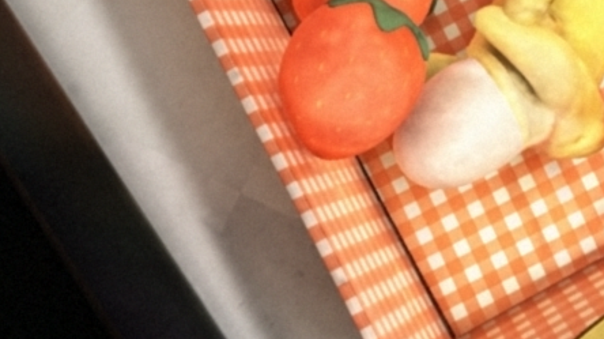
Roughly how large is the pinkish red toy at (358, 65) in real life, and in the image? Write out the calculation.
Physical span ≈ 5.4 cm
Edge pixels: (295, 129), (408, 16)
Span in the image = sqrt((408 - 295)^2 + (129 - 16)^2) = 160 px
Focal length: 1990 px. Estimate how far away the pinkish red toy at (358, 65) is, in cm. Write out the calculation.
Depth = focal length * physical span / span in the image = 1990 * 5.4 / 160 = 67.2 cm
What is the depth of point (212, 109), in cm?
75.4
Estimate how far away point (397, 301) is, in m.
0.70
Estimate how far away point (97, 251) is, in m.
0.73
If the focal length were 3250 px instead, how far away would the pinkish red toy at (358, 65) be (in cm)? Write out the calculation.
Depth = focal length * physical span / span in the image = 3250 * 5.4 / 160 = 109.7 cm
